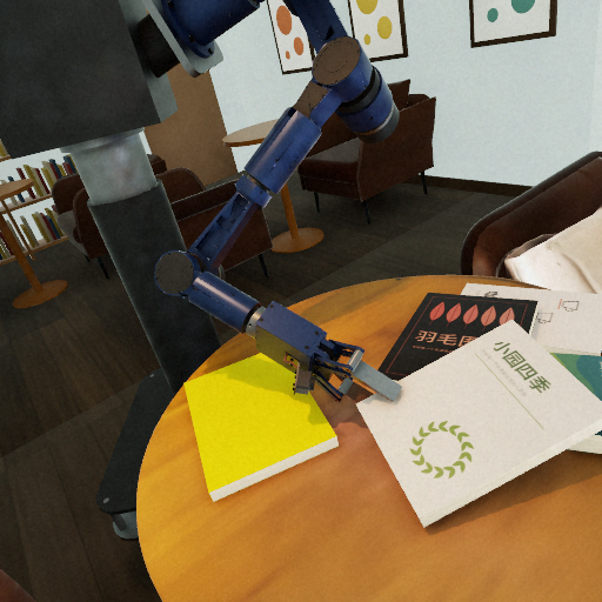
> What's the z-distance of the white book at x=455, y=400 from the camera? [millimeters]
531 mm
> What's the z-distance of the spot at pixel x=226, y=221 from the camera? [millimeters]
682 mm
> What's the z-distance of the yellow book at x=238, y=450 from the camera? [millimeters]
599 mm
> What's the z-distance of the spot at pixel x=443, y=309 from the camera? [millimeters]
733 mm
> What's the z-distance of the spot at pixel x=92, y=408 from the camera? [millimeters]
2056 mm
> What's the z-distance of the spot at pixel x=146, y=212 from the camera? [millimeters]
963 mm
